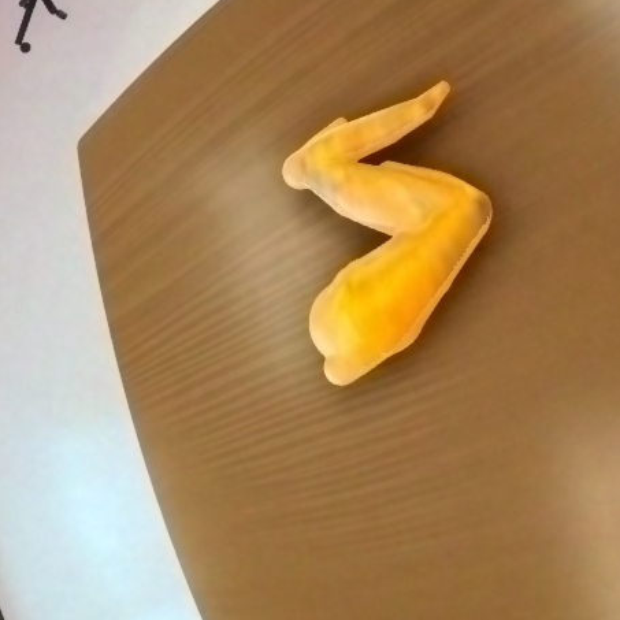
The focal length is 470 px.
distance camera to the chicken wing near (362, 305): 0.106 metres
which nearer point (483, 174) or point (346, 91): point (483, 174)
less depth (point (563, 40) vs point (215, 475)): point (563, 40)
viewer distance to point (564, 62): 0.100 metres
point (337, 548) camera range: 0.132 metres
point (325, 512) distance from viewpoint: 0.134 metres
